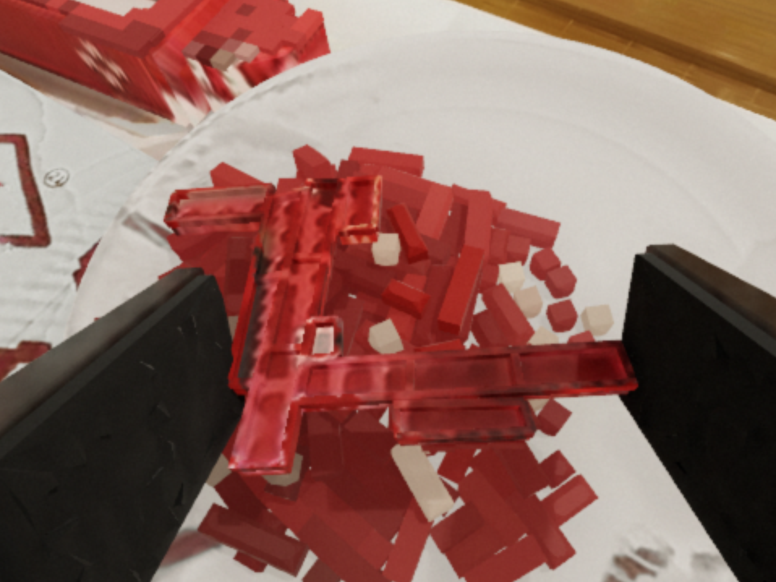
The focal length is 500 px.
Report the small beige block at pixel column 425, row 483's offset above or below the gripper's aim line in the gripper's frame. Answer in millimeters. 35 down
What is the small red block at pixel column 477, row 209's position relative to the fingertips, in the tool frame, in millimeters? 13 right, then 8 up, then 57 forward
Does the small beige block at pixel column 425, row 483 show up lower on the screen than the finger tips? yes
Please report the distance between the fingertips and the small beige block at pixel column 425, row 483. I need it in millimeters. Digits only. 35
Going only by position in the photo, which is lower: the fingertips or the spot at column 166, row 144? the fingertips
